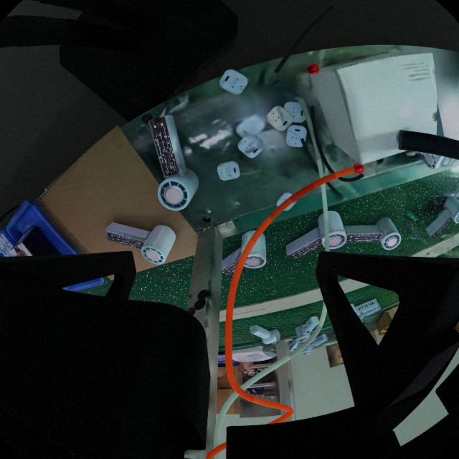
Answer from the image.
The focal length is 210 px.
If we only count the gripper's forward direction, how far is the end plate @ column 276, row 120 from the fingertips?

Approximately 22.8 centimetres.

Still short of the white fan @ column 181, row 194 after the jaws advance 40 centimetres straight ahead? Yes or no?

no

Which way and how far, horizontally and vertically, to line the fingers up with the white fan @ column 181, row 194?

Slide 6.7 centimetres left and 0.2 centimetres up.

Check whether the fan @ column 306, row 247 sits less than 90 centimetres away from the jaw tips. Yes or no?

yes

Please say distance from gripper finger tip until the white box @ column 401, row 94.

29.7 centimetres, roughly.

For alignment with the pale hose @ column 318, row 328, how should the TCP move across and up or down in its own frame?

Shift 13.8 centimetres right and 18.4 centimetres down.

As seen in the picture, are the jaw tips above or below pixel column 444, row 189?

The jaw tips appear below pixel column 444, row 189 in the picture.

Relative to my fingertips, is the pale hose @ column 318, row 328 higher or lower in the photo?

The pale hose @ column 318, row 328 is lower in the photo.

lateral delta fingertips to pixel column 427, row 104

Approximately 27.8 centimetres right.

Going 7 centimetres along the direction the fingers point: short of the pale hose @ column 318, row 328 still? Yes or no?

yes

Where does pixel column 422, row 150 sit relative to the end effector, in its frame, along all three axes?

26.4 centimetres right, 9.1 centimetres up and 11.8 centimetres forward.

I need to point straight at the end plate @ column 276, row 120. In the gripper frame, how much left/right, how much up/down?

The gripper should go 7.3 centimetres right and 11.4 centimetres up.

